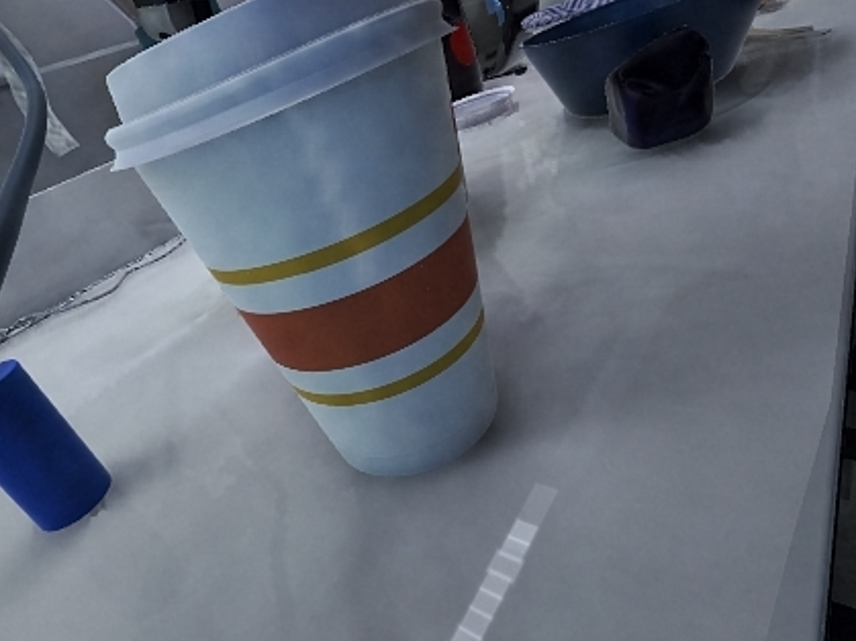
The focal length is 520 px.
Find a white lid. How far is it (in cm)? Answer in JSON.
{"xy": [340, 27], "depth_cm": 9.7}
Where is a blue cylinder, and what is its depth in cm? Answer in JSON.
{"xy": [48, 486], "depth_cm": 18.7}
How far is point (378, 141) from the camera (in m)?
0.11
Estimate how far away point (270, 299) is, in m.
0.12
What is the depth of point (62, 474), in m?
0.19
